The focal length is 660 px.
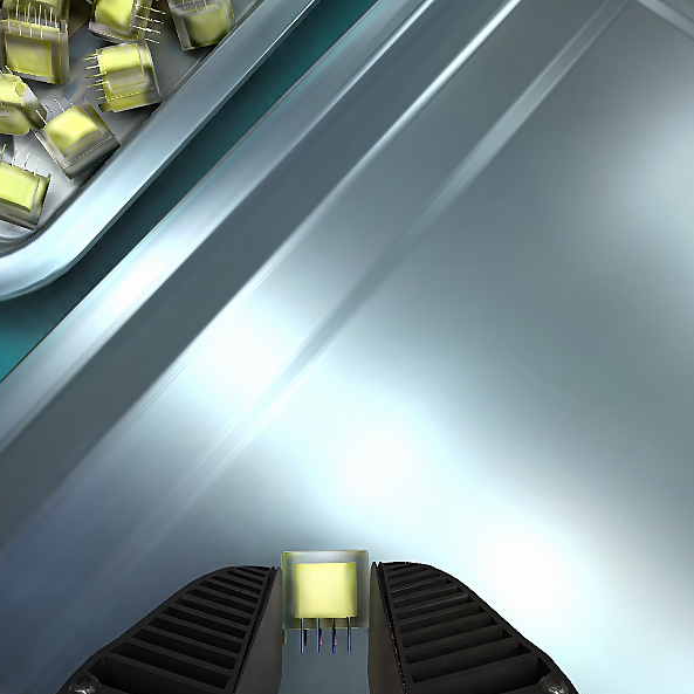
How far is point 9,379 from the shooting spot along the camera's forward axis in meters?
0.162

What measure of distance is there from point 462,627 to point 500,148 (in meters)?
0.144

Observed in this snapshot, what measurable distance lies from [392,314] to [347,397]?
0.088 ft

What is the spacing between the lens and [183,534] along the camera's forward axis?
0.563 feet

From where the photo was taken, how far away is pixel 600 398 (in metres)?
0.181

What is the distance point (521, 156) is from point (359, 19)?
2.41 inches

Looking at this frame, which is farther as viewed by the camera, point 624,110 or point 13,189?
point 624,110

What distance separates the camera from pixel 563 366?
0.183 meters

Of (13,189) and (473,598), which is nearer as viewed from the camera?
(473,598)

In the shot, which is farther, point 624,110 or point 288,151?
point 624,110

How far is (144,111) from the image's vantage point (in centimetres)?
20.2

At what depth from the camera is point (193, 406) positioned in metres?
0.181

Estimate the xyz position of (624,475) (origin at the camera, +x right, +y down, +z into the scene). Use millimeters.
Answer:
(74, 34, 176)

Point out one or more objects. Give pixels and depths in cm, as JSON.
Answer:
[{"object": "transformer", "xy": [324, 602], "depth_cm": 12.8}]

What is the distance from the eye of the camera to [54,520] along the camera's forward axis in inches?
6.82

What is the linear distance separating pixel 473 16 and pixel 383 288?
0.092 metres

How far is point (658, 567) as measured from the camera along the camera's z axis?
17.1 cm

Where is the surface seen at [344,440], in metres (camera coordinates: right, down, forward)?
(-0.001, 0.025, 0.178)
